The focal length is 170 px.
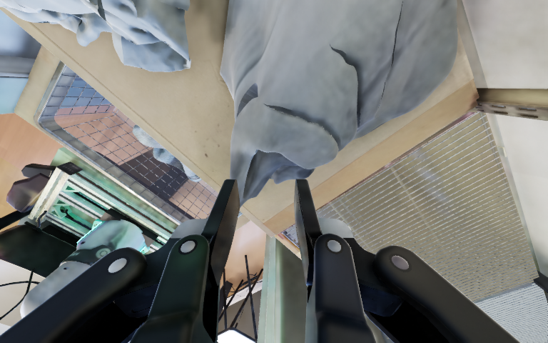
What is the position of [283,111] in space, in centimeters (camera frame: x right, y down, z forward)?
(0.9, -5.3, 15.2)

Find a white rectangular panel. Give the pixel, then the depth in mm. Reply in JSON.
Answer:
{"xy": [237, 336], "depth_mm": 1327}

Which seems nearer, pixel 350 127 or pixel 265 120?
pixel 265 120

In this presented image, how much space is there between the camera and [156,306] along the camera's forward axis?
1.67 inches

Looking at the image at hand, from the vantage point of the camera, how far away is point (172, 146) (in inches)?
12.04

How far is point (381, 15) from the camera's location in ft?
0.515

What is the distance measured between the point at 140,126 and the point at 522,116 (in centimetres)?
56.2

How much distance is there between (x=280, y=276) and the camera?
642 millimetres

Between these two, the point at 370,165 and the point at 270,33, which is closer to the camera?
the point at 270,33

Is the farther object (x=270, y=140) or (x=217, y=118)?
(x=217, y=118)

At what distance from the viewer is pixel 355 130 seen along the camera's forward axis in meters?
0.175

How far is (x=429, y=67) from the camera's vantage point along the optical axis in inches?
8.29

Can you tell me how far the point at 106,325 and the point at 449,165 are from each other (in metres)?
0.479

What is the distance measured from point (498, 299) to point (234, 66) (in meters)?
0.932

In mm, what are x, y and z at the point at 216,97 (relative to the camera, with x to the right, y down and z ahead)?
(-90, -116, 271)

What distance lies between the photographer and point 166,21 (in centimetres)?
16.6

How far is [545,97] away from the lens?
21.2 centimetres

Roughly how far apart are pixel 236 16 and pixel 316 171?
254mm
